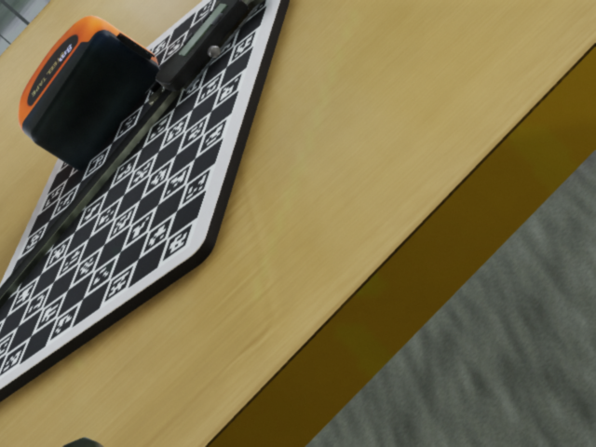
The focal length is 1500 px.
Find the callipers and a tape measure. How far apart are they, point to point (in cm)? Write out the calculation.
Callipers: at (194, 66), depth ~ 79.9 cm
Tape measure: at (90, 95), depth ~ 85.1 cm
Offset in the image plane ~ 6.1 cm
Depth offset = 85.1 - 79.9 = 5.2 cm
Total distance = sqrt(offset in the image plane**2 + depth offset**2) = sqrt(6.1**2 + 5.2**2) = 8.0 cm
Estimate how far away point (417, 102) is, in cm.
58.0
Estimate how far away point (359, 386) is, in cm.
52.7
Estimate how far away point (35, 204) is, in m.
0.921
